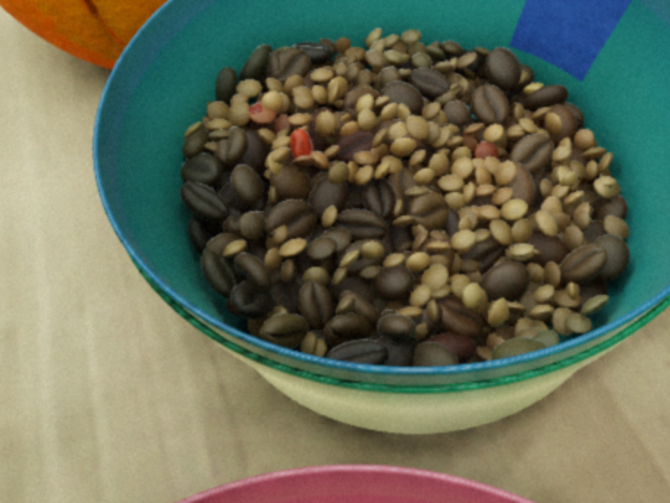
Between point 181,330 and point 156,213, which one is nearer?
point 156,213

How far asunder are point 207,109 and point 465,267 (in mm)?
72

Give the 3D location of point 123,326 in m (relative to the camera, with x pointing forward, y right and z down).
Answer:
(0.166, -0.051, 0.018)

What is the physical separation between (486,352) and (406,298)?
0.02 m

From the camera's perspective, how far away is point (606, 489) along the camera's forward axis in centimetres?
13.3

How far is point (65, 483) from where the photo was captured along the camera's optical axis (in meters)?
0.14

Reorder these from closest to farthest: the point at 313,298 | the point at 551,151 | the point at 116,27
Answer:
the point at 313,298 < the point at 551,151 < the point at 116,27

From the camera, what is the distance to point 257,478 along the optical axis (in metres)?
0.09

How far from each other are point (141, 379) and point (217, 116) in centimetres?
6.3

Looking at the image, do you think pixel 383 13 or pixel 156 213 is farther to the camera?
pixel 383 13

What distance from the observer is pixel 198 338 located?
162 millimetres

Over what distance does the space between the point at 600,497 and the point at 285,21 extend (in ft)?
0.42

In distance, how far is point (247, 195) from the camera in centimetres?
14.6

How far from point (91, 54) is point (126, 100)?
6.8 centimetres

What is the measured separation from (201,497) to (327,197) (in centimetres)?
7.3

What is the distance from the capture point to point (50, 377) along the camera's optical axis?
6.30 inches

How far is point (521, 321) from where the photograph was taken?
13.7cm

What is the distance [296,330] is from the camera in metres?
0.13

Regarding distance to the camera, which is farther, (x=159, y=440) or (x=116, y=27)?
(x=116, y=27)

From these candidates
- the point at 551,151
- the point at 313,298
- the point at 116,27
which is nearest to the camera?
the point at 313,298

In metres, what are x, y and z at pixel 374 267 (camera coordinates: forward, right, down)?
(0.142, 0.008, 0.003)

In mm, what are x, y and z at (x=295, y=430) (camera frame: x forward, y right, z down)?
(147, -9, 39)

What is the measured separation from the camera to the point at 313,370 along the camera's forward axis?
0.328 feet
